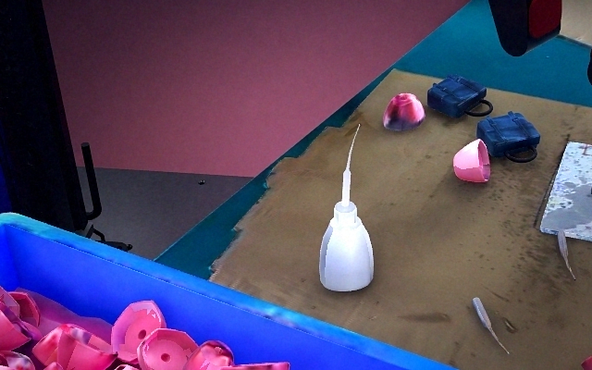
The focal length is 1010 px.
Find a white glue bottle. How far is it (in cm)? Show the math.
Position in the image: (339, 239)
Edge pixels: (321, 246), (371, 246)
Span in pixels = 371 - 321 = 50 px
Physical span: about 3.3 cm
Depth = focal length * physical span / span in pixels = 1010 * 3.3 / 50 = 66.7 cm
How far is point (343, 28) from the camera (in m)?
2.57
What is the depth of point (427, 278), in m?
0.69
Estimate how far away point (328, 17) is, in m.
2.63
